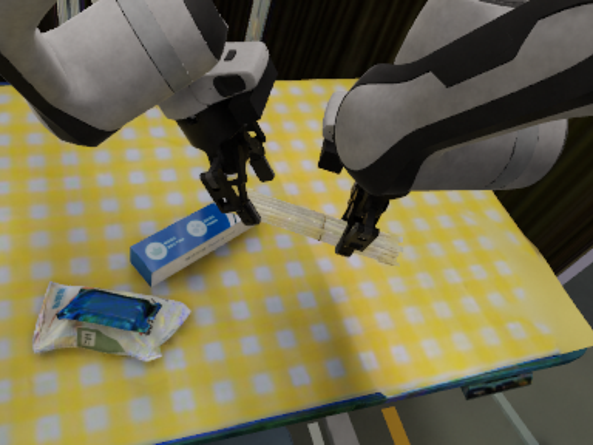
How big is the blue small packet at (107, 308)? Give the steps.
Physical size ≈ 10.5 cm
Edges: (69, 302), (154, 317)
Size in the image = √((154 - 69)² + (317 - 302)²) = 86 px
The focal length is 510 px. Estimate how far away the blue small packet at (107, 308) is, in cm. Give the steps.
Distance from the camera = focal length × physical size / size in the image = 510 × 10.5 / 86 = 62.3 cm
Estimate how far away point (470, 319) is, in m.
0.79
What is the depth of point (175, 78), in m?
0.42
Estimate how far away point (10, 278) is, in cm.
68.9
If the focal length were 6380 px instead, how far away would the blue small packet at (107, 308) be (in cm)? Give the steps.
Distance from the camera = focal length × physical size / size in the image = 6380 × 10.5 / 86 = 779.0 cm
